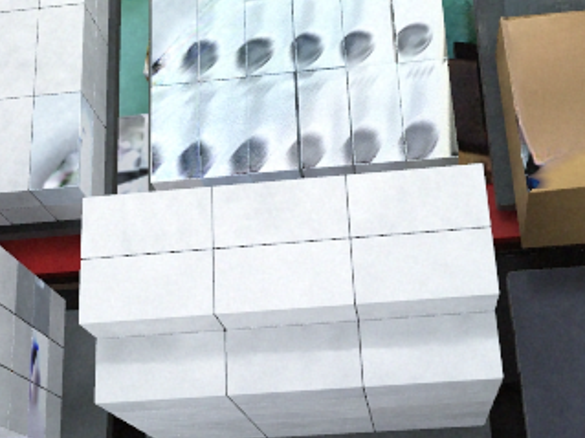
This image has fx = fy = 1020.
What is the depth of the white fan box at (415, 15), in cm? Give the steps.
True span ≈ 6.8 cm
Edge pixels: (392, 18), (443, 13)
Span in pixels = √((443 − 392)² + (18 − 13)²) = 51 px
Distance from the camera = focal length × true span ÷ span in pixels = 1020 × 6.8 ÷ 51 = 136.0 cm
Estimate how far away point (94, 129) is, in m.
1.457
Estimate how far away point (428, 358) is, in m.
1.019
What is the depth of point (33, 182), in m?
1.364
